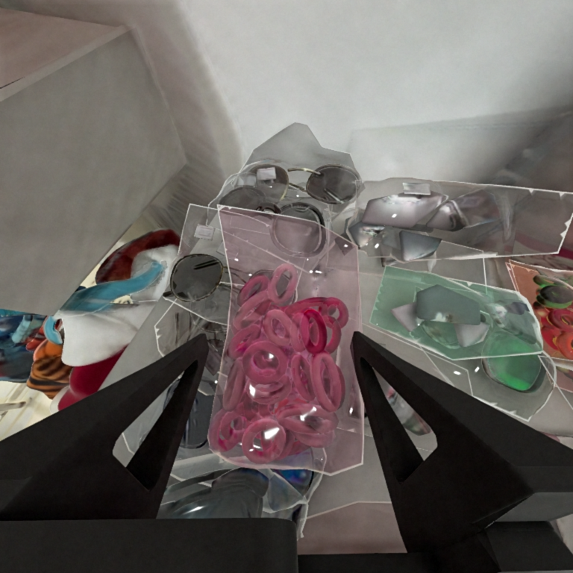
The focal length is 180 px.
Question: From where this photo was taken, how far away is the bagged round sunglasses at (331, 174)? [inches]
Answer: 7 inches

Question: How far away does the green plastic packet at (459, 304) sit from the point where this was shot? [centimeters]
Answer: 13 centimeters

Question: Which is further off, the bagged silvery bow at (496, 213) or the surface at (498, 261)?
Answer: The surface at (498, 261)

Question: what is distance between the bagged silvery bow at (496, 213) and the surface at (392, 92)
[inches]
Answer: 5 inches

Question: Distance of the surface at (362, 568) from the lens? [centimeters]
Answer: 5 centimeters

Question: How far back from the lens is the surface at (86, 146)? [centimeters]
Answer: 15 centimeters

